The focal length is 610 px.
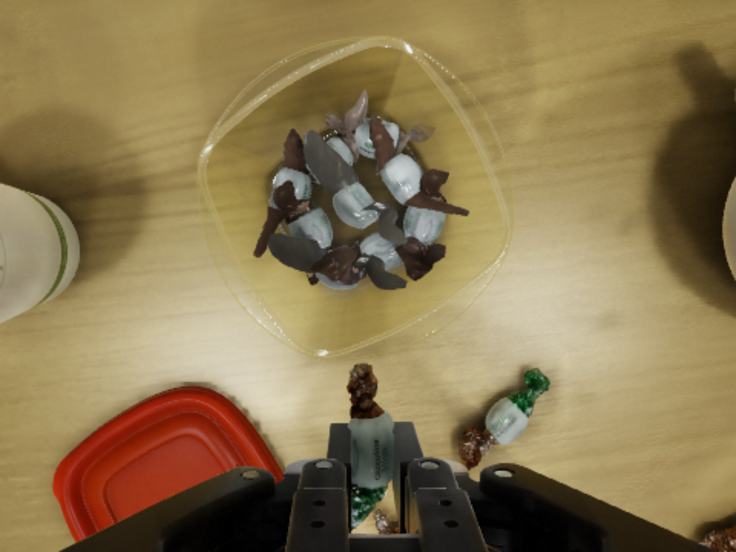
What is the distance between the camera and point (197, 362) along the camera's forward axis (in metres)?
0.318

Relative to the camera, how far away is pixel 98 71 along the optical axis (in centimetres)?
30.7

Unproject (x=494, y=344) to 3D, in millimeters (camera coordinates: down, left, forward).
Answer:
(36, -66, 318)

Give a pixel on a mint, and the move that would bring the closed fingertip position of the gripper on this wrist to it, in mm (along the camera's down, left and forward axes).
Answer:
[407, 184], offset (-104, -17, 87)

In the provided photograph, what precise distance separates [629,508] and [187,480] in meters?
0.234

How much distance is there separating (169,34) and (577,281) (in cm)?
24.4

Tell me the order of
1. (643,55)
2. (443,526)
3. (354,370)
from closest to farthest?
(443,526) → (354,370) → (643,55)

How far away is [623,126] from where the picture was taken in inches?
12.23

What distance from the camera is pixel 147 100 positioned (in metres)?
0.308

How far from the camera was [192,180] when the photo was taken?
311 mm

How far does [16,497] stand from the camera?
1.060ft

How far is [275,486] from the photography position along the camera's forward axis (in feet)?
0.508

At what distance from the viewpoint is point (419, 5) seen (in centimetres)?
30.6

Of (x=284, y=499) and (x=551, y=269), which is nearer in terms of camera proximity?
(x=284, y=499)

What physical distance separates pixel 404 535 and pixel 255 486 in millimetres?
40

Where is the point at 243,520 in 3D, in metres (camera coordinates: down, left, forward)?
(0.061, 0.031, 0.149)

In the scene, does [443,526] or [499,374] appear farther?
[499,374]

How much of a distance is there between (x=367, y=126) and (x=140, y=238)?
13.1 cm
